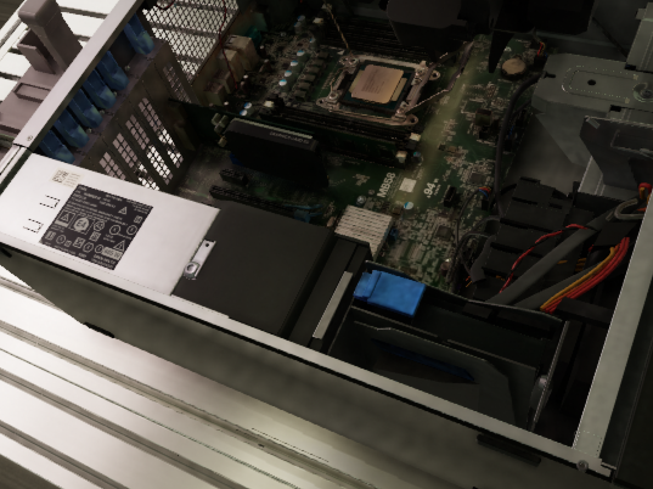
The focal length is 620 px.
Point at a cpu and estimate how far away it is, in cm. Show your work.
Location: (367, 80)
Edges: (352, 81), (403, 91)
Size in pixels = sqrt((403 - 352)^2 + (91 - 81)^2) = 52 px
Actual size ≈ 5.1 cm
Depth = focal length * actual size / size in pixels = 620 * 5.1 / 52 = 60.8 cm
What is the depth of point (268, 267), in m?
0.357
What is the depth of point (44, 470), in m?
0.518
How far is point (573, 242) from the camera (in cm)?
37.2
